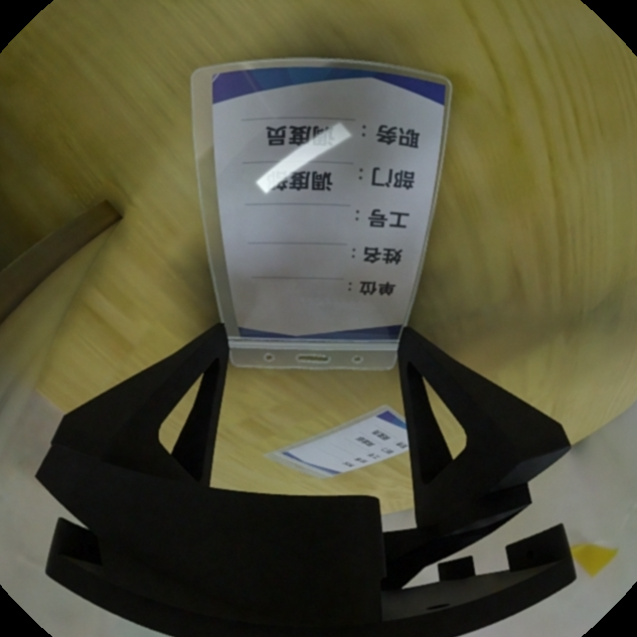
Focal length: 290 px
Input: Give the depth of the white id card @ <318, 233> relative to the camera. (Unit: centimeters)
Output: About 8.7 centimeters.
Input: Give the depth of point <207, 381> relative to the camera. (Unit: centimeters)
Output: About 10.3 centimeters.
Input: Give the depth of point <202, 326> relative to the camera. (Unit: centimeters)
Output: About 12.8 centimeters.
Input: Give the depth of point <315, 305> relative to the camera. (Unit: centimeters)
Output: About 10.5 centimeters.
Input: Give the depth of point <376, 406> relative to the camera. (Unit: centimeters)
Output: About 16.7 centimeters.
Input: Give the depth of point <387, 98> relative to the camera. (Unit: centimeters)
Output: About 6.1 centimeters.
